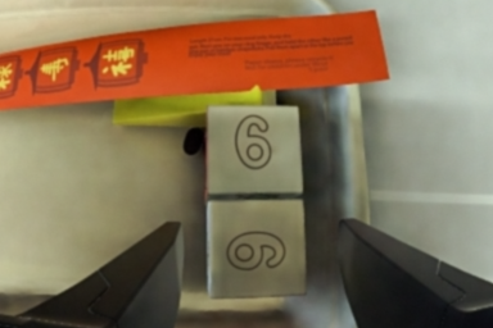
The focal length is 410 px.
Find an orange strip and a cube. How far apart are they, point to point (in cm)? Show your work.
Orange strip: pixel (321, 60), depth ≈ 13.8 cm
Cube: pixel (236, 254), depth ≈ 12.0 cm
Offset in the image plane ≈ 6.9 cm
Depth offset = 13.8 − 12.0 = 1.8 cm
Straight-line distance = √(offset in the image plane² + depth offset²) = √(6.9² + 1.8²) = 7.1 cm
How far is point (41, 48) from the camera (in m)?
0.156
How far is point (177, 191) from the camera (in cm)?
15.3
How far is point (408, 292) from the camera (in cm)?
6.7
